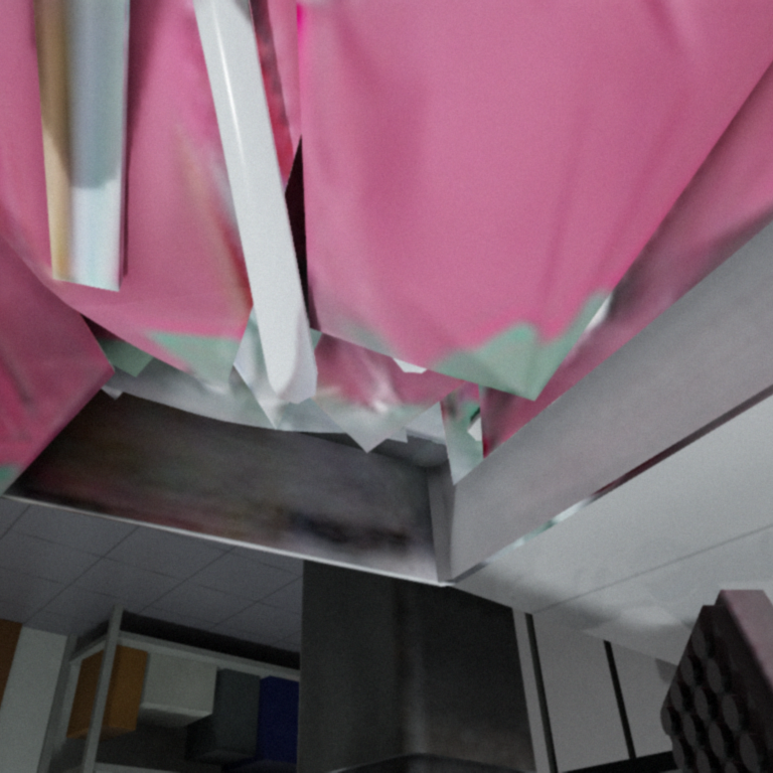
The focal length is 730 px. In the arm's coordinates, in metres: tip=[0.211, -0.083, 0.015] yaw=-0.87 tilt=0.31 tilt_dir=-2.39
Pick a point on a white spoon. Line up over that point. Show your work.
White spoon: pixel (249, 189)
Going straight down, the gripper lands at: (291, 307)
Offset right in the image ~ -0.004 m
Offset up in the image ~ 0.023 m
Image right, in the arm's axes = (cos(yaw), sin(yaw)) = (cos(-0.87), sin(-0.87)) = (0.645, -0.764)
Image up, in the arm's axes = (-sin(yaw), cos(yaw)) = (0.764, 0.645)
Move = offset right * image right + offset up * image up = -0.004 * (0.645, -0.764) + 0.023 * (0.764, 0.645) = (0.015, 0.018) m
New position = tip + move = (0.211, -0.083) + (0.015, 0.018) = (0.226, -0.065) m
Length of the move = sqrt(0.015**2 + 0.018**2) = 0.023 m
Already lined up (within 0.02 m)? 0.023 >= 0.02, so no
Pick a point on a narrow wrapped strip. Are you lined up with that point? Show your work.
Narrow wrapped strip: pixel (80, 66)
Going straight down, the gripper lands at: (291, 307)
Offset right in the image ~ -0.025 m
Offset up in the image ~ 0.039 m
Image right, in the arm's axes = (cos(yaw), sin(yaw)) = (cos(-0.87), sin(-0.87)) = (0.645, -0.764)
Image up, in the arm's axes = (-sin(yaw), cos(yaw)) = (0.764, 0.645)
Move = offset right * image right + offset up * image up = -0.025 * (0.645, -0.764) + 0.039 * (0.764, 0.645) = (0.014, 0.044) m
New position = tip + move = (0.211, -0.083) + (0.014, 0.044) = (0.225, -0.039) m
Length of the move = sqrt(0.014**2 + 0.044**2) = 0.046 m
Lined up (within 0.02 m)? 0.046 >= 0.02, so no
